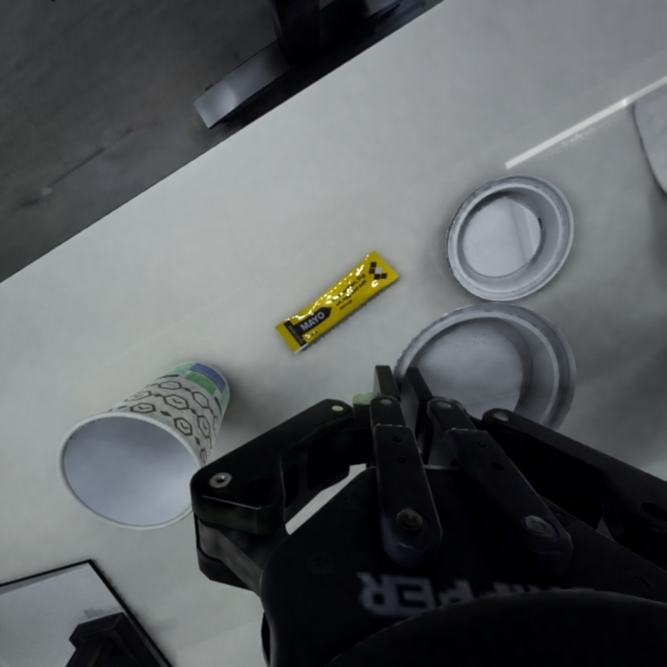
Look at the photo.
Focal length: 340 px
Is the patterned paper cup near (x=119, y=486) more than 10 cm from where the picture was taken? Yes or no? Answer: Yes.
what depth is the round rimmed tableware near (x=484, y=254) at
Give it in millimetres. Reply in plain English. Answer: The distance from the camera to the round rimmed tableware near (x=484, y=254) is 274 mm.
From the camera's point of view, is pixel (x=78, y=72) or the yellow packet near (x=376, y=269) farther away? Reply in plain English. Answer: Of the yellow packet near (x=376, y=269) and pixel (x=78, y=72), the more remote from the camera is pixel (x=78, y=72).
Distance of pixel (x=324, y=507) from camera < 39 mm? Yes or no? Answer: No.
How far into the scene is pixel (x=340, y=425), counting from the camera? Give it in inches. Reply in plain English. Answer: Along the camera's viewing axis, pixel (x=340, y=425) is 4.5 in out.
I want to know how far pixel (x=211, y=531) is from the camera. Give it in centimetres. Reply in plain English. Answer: Pixel (x=211, y=531) appears at a camera distance of 8.1 cm.
